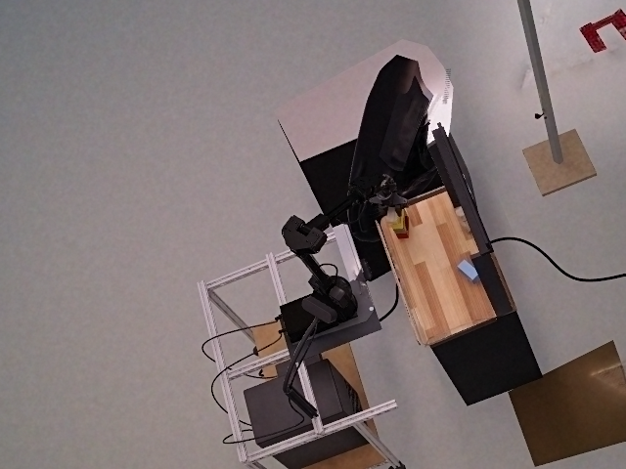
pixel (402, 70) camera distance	3.26 m
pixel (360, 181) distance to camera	2.73 m
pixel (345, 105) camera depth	3.29 m
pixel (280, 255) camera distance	3.09 m
